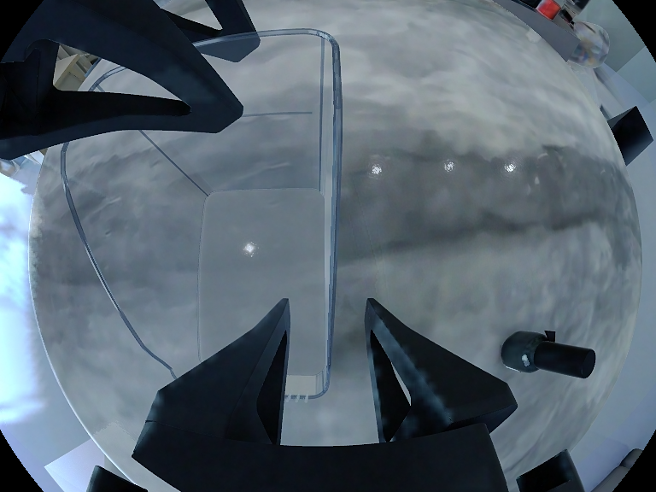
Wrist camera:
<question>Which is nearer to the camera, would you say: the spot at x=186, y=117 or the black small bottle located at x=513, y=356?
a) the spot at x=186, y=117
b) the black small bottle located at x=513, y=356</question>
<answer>a) the spot at x=186, y=117</answer>
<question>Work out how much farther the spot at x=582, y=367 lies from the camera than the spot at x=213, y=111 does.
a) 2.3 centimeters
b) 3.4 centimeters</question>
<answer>a) 2.3 centimeters</answer>
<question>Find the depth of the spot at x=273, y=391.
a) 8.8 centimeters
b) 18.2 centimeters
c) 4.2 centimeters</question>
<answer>a) 8.8 centimeters</answer>
